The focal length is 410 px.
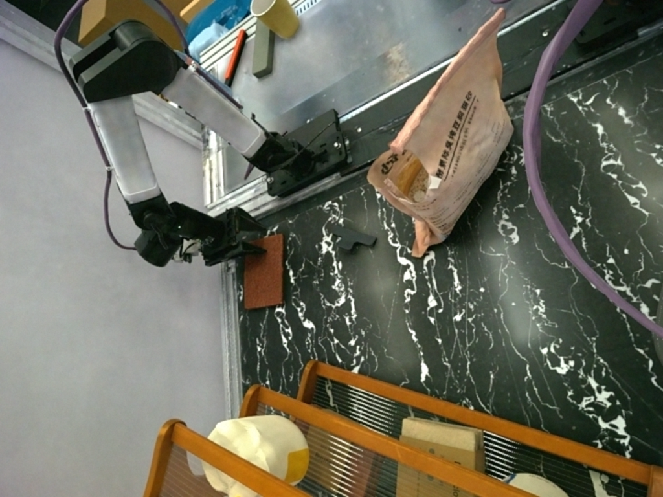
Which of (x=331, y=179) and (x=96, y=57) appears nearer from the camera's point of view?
(x=96, y=57)

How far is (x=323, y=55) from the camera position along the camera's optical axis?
946 mm

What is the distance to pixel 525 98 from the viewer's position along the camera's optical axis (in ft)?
2.23

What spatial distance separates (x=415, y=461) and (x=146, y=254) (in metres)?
0.57

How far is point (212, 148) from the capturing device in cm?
110.9

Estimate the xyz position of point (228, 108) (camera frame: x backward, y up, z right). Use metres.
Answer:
(-0.664, 0.226, -0.166)

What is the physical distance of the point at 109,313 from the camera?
0.76 metres

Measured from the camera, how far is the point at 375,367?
0.69 metres

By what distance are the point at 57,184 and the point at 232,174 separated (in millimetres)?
372

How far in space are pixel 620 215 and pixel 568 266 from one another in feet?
0.31

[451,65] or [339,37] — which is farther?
[339,37]

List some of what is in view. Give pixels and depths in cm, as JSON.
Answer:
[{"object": "grey rectangular block", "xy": [265, 41], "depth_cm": 103.7}, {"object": "yellow-tan cup", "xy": [274, 10], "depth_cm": 94.0}, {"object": "red craft knife", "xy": [230, 76], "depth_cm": 110.1}, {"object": "black bag clip", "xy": [350, 239], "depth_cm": 76.7}]

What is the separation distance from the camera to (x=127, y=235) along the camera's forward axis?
2.792ft

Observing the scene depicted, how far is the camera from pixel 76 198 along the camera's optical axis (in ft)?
2.57

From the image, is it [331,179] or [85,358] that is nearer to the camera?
[85,358]

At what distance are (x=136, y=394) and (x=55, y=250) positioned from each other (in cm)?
29.4

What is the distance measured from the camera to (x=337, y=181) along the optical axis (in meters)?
0.85

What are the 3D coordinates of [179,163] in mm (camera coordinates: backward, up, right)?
(-1048, 216, -386)
